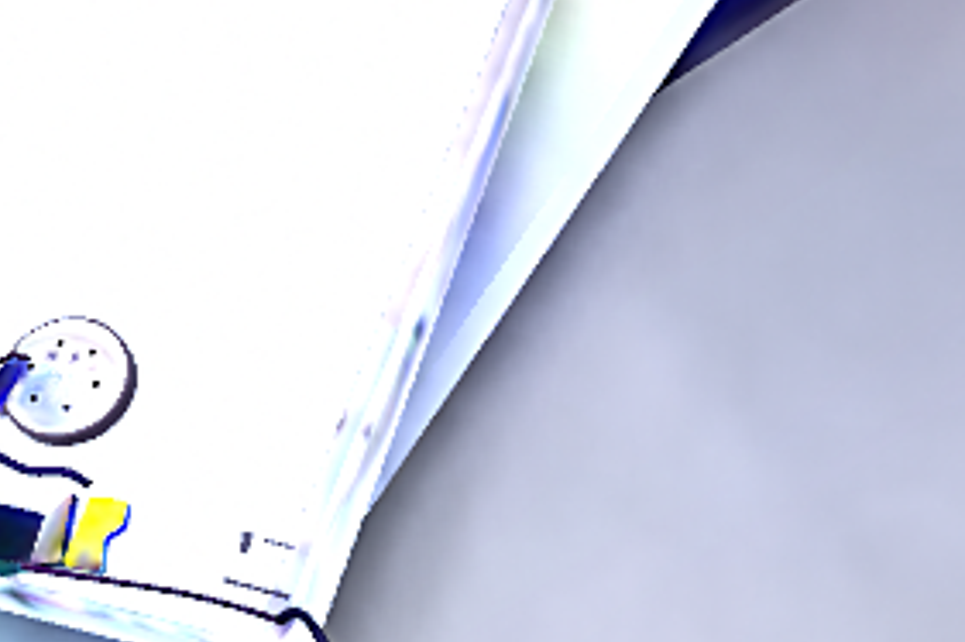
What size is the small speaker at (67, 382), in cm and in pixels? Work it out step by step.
Real size: about 2.6 cm
Edges: (28, 439), (107, 326)
Size in the image = sqrt((107 - 28)^2 + (439 - 326)^2) = 138 px
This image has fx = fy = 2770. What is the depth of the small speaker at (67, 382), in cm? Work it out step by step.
Depth = focal length * real size / size in the image = 2770 * 2.6 / 138 = 52.2 cm
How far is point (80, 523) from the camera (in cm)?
51.4
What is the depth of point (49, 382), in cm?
52.4
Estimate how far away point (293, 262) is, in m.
0.532
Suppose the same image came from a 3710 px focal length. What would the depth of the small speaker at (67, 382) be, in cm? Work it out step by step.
Depth = focal length * real size / size in the image = 3710 * 2.6 / 138 = 69.9 cm
